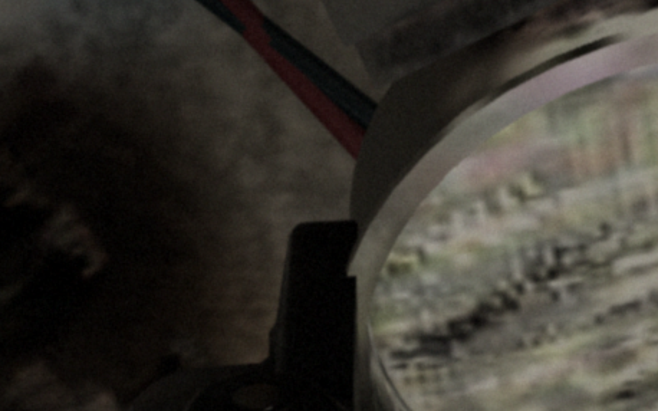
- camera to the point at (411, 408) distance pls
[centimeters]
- Approx. 16.9 centimeters
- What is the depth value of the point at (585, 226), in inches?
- Approx. 5.9 inches
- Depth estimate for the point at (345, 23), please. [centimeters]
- Approx. 12.1 centimeters
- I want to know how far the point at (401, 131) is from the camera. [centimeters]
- Approx. 15.0 centimeters
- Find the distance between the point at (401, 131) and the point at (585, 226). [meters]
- Approx. 0.020 meters
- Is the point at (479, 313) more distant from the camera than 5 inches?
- Yep
